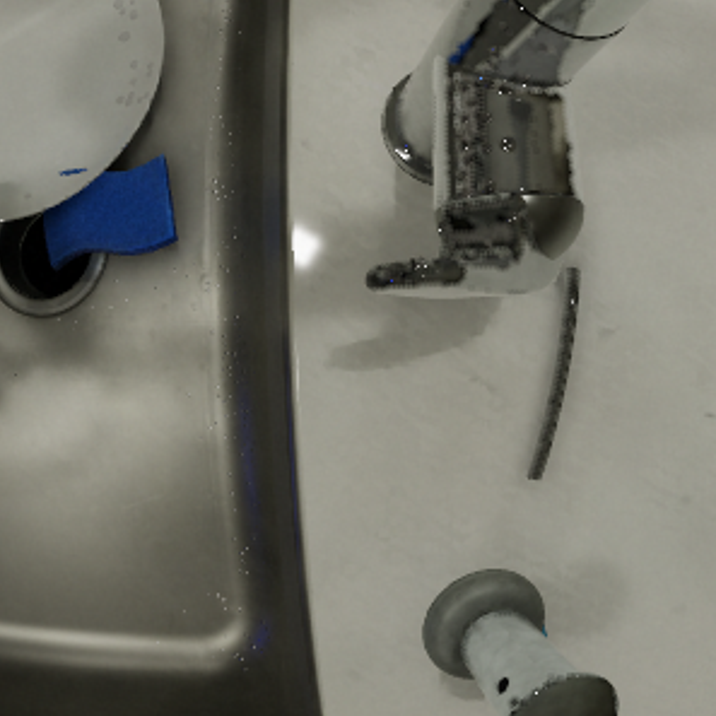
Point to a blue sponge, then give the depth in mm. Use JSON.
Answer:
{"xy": [114, 218], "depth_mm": 420}

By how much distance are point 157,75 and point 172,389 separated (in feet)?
0.81

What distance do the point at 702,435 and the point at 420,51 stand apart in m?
0.21

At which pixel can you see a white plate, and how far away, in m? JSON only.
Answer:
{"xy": [42, 51], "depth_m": 0.417}

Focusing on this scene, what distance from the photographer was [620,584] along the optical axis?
238 millimetres

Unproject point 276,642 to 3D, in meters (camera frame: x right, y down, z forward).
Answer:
(-0.066, 0.224, 0.432)

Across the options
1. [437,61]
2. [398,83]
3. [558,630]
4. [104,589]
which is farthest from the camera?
[104,589]

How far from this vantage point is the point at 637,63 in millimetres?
234

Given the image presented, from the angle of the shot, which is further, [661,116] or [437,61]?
[661,116]

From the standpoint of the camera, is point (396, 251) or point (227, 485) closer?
point (396, 251)

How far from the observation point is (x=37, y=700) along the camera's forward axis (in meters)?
0.38

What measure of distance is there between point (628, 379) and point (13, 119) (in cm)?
49.2

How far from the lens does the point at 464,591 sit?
8.76 inches

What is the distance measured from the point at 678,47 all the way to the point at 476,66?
0.587 feet

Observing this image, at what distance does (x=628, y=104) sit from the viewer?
0.23m

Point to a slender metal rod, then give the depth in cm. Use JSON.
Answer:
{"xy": [548, 420], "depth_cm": 22.6}

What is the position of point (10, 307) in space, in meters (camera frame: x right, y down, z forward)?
(-0.288, -0.033, 0.438)

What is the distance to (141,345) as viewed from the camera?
0.45 meters

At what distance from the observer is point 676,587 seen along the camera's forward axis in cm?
24.2

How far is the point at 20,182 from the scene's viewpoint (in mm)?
415
